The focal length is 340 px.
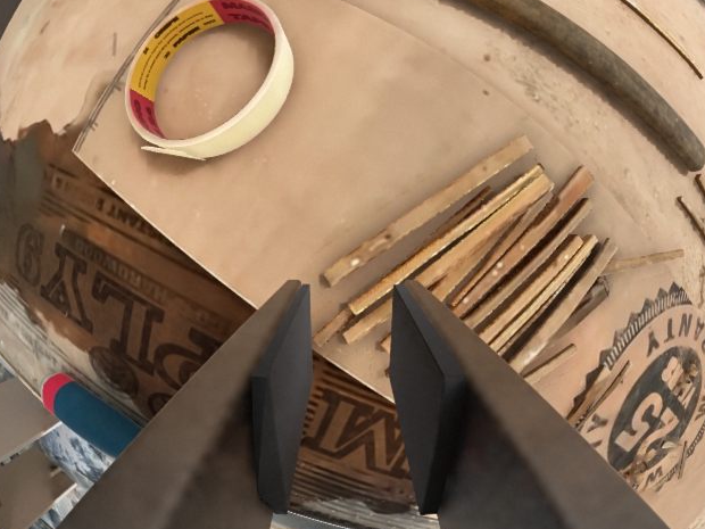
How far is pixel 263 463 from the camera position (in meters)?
0.038

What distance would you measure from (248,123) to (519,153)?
125mm

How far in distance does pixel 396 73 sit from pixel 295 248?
98mm

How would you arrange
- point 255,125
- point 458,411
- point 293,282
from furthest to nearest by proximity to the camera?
1. point 255,125
2. point 293,282
3. point 458,411

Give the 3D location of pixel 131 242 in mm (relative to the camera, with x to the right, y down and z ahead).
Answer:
(-136, -14, 176)

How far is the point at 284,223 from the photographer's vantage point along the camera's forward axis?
5.98 inches

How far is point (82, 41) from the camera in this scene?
16.9 cm

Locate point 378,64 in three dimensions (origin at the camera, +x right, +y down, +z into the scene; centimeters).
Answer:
(1.3, -9.8, 14.4)

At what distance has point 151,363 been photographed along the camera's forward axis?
7.11 inches

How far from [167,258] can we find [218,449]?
0.177 metres

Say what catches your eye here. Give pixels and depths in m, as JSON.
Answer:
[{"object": "wooden handled hammer", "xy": [529, 8], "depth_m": 0.135}, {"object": "masking tape roll", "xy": [140, 100], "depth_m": 0.138}, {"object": "wooden stick", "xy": [582, 406], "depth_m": 0.146}]

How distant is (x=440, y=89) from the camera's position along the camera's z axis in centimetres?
14.4

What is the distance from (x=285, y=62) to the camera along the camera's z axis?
13.1cm

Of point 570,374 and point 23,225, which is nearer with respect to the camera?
point 570,374

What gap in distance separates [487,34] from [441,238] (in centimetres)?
13.5

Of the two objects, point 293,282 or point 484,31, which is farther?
point 484,31

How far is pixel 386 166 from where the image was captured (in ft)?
0.485

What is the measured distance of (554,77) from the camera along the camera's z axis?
156mm
